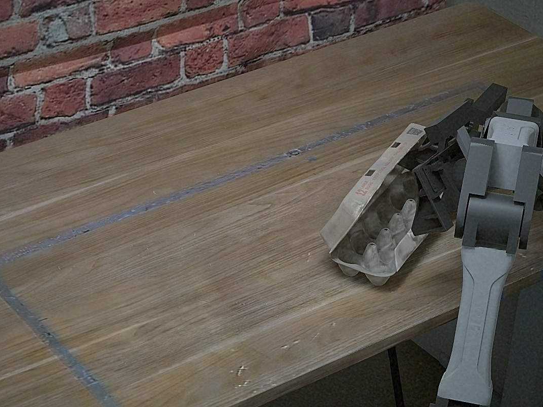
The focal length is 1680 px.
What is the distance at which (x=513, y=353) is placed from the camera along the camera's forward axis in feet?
11.515

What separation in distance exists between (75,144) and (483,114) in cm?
71.0

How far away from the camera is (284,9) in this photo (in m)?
3.090

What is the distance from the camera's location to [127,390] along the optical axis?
90.79 inches

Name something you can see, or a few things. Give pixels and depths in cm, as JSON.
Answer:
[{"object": "egg carton", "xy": [381, 222], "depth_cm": 267.0}]

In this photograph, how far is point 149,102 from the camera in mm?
2960

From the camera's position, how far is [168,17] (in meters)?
2.905

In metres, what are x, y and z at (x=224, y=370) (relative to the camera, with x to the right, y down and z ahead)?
(-0.066, 0.233, 2.355)

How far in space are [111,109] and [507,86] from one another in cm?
72.8

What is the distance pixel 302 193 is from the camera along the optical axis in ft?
9.001

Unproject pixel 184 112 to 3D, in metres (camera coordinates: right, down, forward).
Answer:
(-0.152, -0.159, 2.937)

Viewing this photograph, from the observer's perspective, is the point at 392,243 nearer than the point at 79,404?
No

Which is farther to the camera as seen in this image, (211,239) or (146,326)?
(211,239)

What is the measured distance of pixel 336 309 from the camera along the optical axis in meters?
2.486

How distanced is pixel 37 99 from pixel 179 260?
0.434m

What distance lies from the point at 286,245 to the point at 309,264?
59 millimetres

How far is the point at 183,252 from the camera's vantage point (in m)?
2.586

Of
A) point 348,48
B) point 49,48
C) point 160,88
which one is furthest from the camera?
point 348,48
